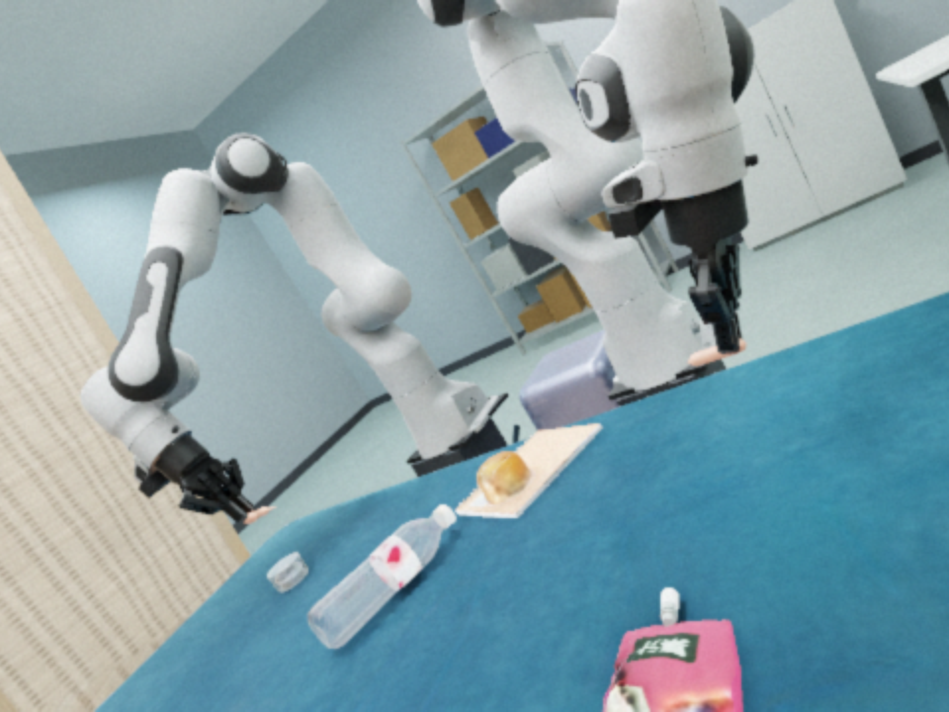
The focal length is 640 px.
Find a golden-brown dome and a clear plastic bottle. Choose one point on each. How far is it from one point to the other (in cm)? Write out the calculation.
Golden-brown dome: pixel (507, 467), depth ≈ 90.0 cm
Clear plastic bottle: pixel (346, 620), depth ≈ 77.8 cm
Difference across the image ≈ 25.8 cm
Depth difference = 90.0 − 77.8 = 12.2 cm
Straight-line distance = √(difference across the image² + depth difference²) = √(25.8² + 12.2²) = 28.5 cm
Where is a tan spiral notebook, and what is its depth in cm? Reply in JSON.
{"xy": [548, 453], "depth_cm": 97.4}
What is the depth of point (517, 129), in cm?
95.5
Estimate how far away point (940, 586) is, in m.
0.431
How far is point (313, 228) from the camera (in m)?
1.200
